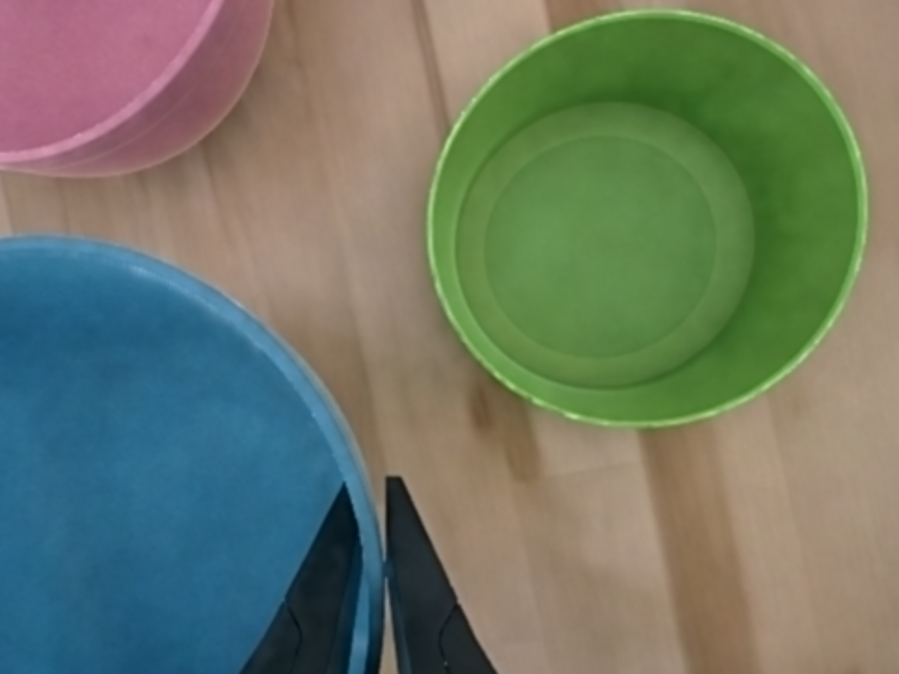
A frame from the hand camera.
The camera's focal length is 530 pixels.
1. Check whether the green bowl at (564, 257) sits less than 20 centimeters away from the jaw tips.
yes
